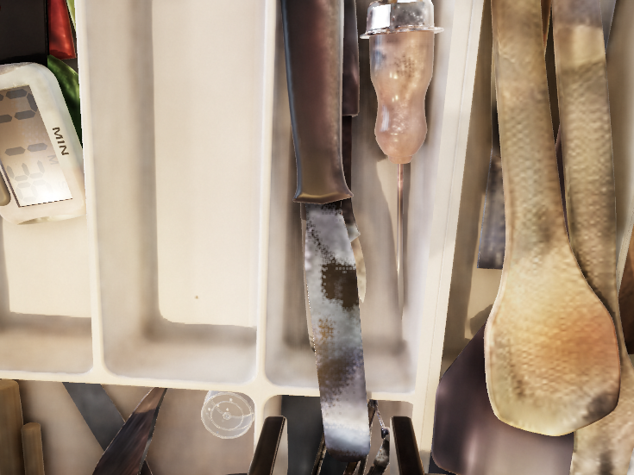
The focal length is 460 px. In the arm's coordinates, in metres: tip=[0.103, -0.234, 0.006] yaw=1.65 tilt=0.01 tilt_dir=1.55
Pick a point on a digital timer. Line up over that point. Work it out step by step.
Digital timer: at (32, 165)
Going straight down, the gripper lands at: (339, 332)
Offset right in the image ≈ -0.172 m
Offset up in the image ≈ 0.090 m
Image right, in the arm's axes = (cos(yaw), sin(yaw)) = (cos(1.65), sin(1.65)) = (-0.079, 0.997)
Image up, in the arm's axes = (-sin(yaw), cos(yaw)) = (-0.997, -0.079)
Move = offset right · image right + offset up · image up = -0.172 · (-0.079, 0.997) + 0.090 · (-0.997, -0.079) = (-0.076, -0.179) m
Goal = tip + move = (0.103, -0.234) + (-0.076, -0.179) = (0.027, -0.413) m
Length of the move = √((-0.076)² + (-0.179)²) = 0.194 m
Lined up before the move (within 0.02 m)? 0.194 ≥ 0.02, so no
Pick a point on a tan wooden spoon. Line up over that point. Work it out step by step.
Tan wooden spoon: at (526, 376)
Going straight down, the gripper lands at: (339, 332)
Offset right in the image ≈ 0.102 m
Offset up in the image ≈ -0.023 m
Image right, in the arm's axes = (cos(yaw), sin(yaw)) = (cos(1.65), sin(1.65)) = (-0.079, 0.997)
Image up, in the arm's axes = (-sin(yaw), cos(yaw)) = (-0.997, -0.079)
Move = offset right · image right + offset up · image up = 0.102 · (-0.079, 0.997) + (-0.023) · (-0.997, -0.079) = (0.015, 0.104) m
Goal = tip + move = (0.103, -0.234) + (0.015, 0.104) = (0.118, -0.130) m
Length of the move = √(0.015² + 0.104²) = 0.105 m
Lined up before the move (within 0.02 m)? 0.105 ≥ 0.02, so no
